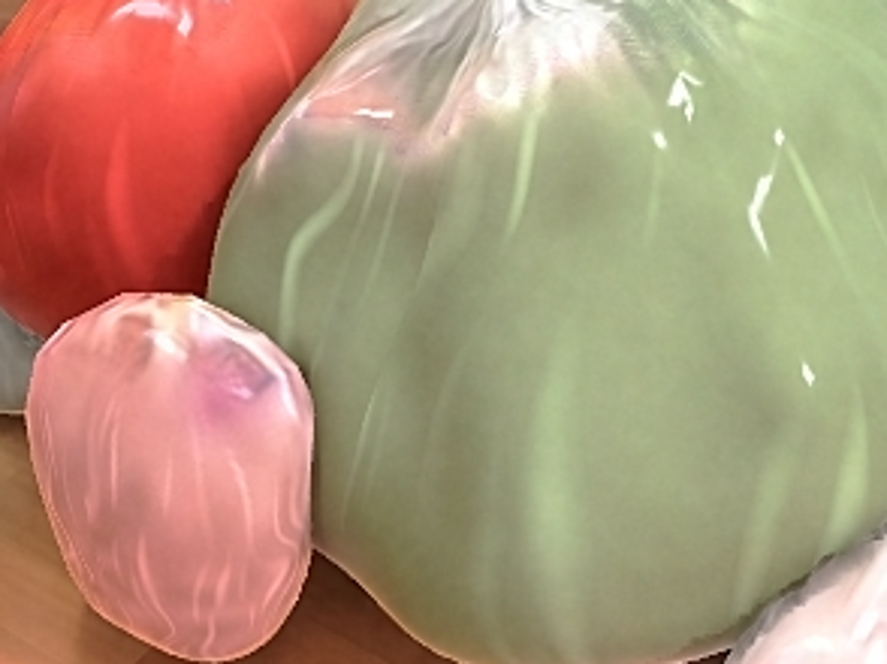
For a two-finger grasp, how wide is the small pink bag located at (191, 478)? Approx. 6.9 inches
